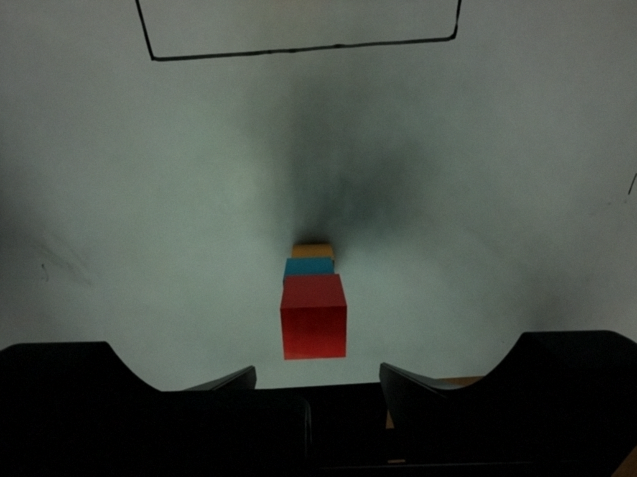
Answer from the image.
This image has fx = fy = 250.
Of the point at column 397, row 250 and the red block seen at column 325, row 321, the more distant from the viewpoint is the point at column 397, row 250.
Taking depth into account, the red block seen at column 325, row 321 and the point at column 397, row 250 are 0.148m apart.
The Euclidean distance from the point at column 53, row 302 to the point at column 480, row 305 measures 0.486m.
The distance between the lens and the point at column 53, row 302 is 0.275m.
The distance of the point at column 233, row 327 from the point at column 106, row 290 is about 0.141m.
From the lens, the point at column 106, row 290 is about 0.272m away.
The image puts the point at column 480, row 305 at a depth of 0.299m.
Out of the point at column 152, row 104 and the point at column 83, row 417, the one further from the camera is the point at column 152, row 104.
